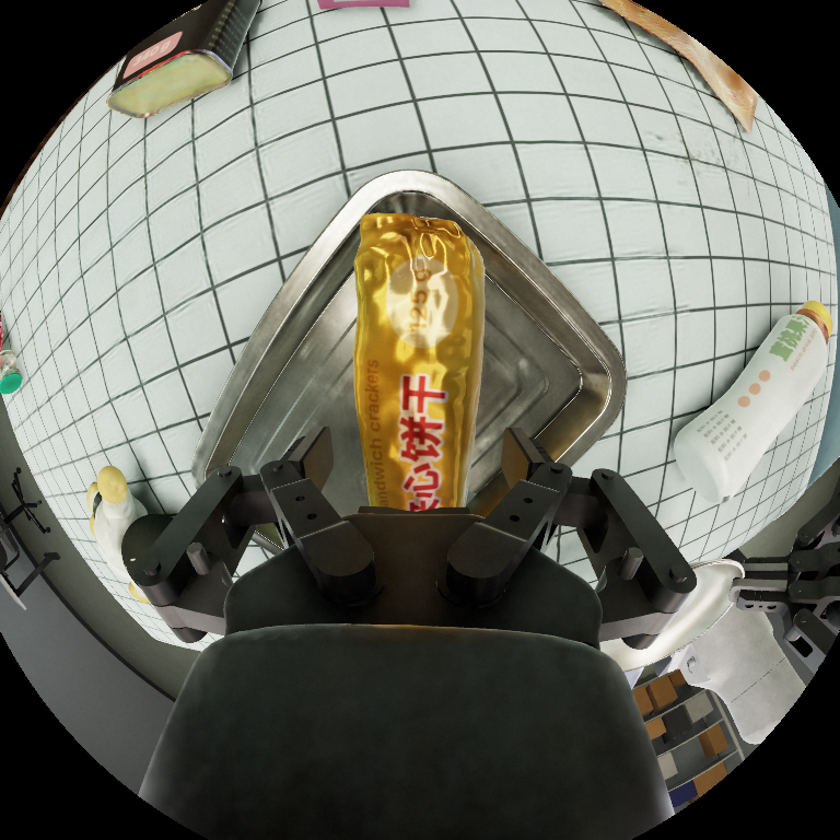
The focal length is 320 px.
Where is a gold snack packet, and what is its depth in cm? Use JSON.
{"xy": [406, 340], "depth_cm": 11.6}
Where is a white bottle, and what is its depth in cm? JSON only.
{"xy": [751, 412], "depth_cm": 13.1}
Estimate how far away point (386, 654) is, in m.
0.023
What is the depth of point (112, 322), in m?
0.153
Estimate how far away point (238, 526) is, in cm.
10.0
